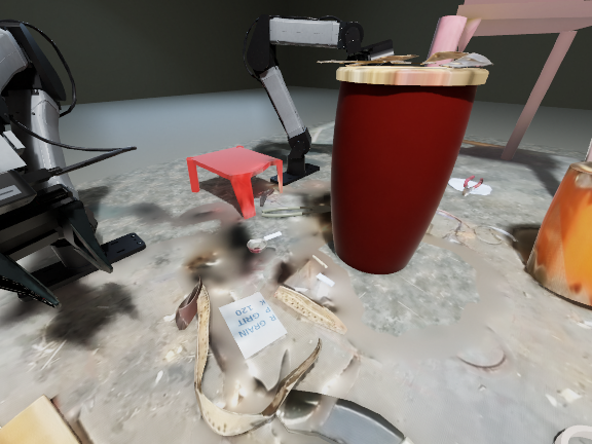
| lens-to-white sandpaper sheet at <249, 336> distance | 14.6 in |
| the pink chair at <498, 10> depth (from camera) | 23.7 in |
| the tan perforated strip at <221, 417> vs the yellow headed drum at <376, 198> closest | The tan perforated strip |
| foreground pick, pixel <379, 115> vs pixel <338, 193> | Pixel <379, 115> |
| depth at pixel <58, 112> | 18.9 in |
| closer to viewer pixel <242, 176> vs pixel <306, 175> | Pixel <242, 176> |
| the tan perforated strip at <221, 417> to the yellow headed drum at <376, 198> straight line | 13.3 in |
